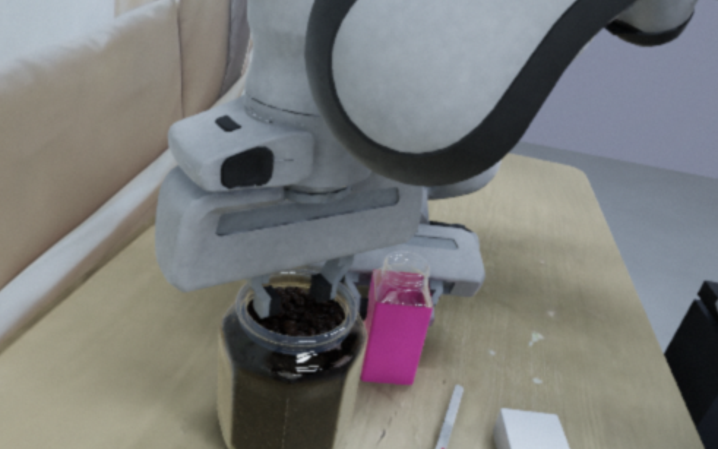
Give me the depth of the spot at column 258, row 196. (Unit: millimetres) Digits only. 336
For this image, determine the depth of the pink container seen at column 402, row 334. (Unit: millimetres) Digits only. 526
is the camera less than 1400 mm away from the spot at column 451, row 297 Yes.
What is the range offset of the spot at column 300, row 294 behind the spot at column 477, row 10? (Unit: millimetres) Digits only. 269
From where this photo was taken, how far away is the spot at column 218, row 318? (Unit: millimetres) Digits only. 611
